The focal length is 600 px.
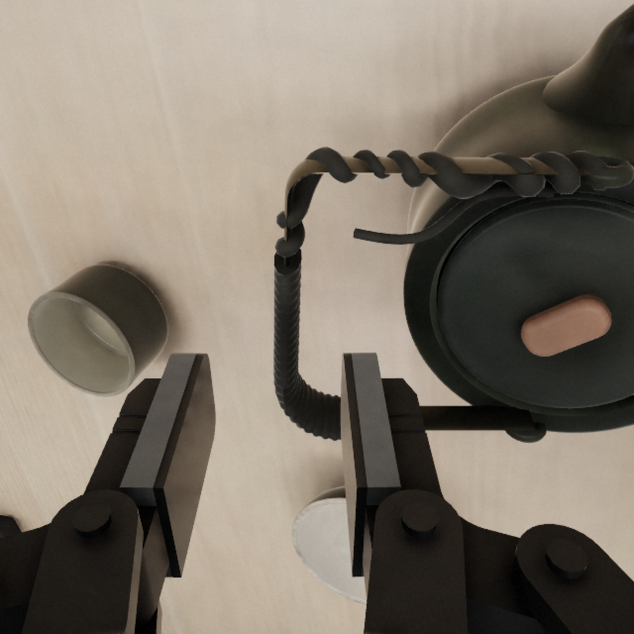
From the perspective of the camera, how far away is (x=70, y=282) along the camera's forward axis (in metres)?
0.267

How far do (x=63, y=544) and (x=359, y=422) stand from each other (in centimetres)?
4.8

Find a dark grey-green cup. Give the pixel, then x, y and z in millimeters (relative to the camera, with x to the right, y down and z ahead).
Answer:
(87,309), at (-116, -4, 303)

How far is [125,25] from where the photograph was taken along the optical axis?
22.2 centimetres

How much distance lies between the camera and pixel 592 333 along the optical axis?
0.144m

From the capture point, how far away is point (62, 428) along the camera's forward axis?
0.374 metres

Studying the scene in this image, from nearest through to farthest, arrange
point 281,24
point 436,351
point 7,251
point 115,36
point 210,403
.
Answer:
1. point 210,403
2. point 436,351
3. point 281,24
4. point 115,36
5. point 7,251

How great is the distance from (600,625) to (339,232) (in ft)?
0.595

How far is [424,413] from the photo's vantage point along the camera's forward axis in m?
0.168

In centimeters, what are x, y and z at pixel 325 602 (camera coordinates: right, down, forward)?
(0.5, 17.9, 37.5)

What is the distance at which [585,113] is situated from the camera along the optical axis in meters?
0.143

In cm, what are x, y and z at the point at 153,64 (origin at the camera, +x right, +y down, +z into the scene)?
(-6.2, -9.5, 22.6)

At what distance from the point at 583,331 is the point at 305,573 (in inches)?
10.95

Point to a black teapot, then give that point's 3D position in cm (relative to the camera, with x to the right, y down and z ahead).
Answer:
(548, 153), at (5.0, -3.6, 13.0)

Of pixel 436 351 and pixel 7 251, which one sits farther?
pixel 7 251

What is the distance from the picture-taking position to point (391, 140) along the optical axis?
0.689ft

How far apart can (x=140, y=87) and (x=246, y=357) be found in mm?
127

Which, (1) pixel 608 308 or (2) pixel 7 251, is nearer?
(1) pixel 608 308

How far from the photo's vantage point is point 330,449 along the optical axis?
0.989 ft
